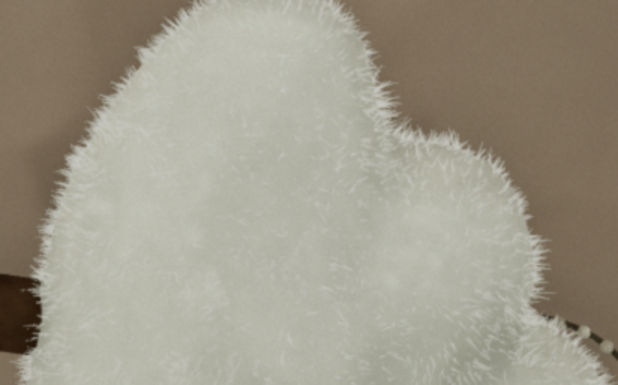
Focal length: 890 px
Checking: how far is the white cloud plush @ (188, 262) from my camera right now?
3.9 in.
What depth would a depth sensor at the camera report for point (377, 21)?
6.5 in.
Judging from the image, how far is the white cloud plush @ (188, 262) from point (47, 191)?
3.2 in.
